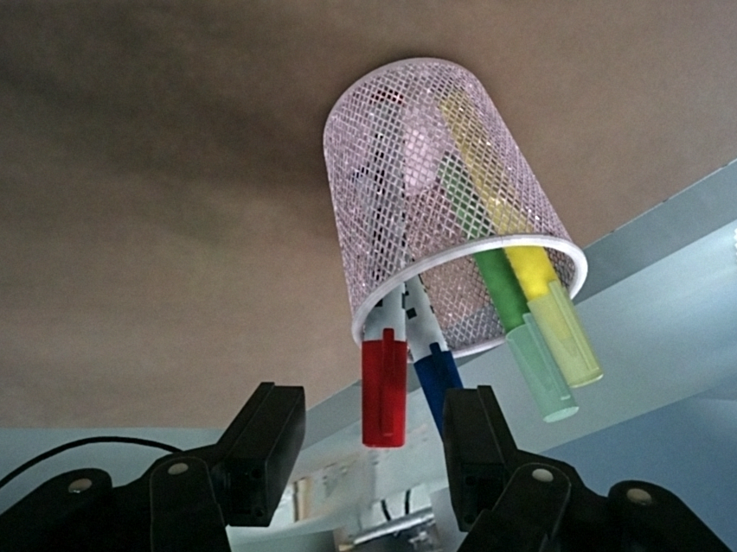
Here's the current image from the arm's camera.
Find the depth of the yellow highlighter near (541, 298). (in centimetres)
18.2 cm
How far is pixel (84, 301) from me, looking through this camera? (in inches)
11.5 in
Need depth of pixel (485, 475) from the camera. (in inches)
4.7 in
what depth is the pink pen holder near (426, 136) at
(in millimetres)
170 mm
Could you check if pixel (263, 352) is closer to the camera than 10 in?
no
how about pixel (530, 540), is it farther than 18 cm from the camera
no
